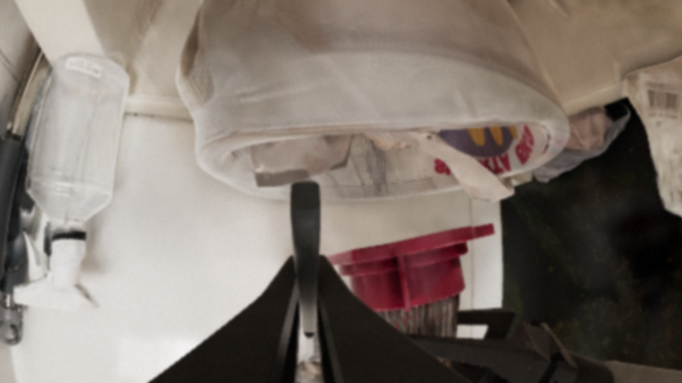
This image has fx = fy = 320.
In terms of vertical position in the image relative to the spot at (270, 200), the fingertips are further down.
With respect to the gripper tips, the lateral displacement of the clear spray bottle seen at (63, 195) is 17.6 centimetres to the left.
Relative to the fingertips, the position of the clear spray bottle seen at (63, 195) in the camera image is higher.
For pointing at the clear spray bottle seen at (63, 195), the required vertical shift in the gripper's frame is down.
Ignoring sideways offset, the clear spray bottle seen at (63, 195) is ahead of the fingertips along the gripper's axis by 7.5 centimetres.
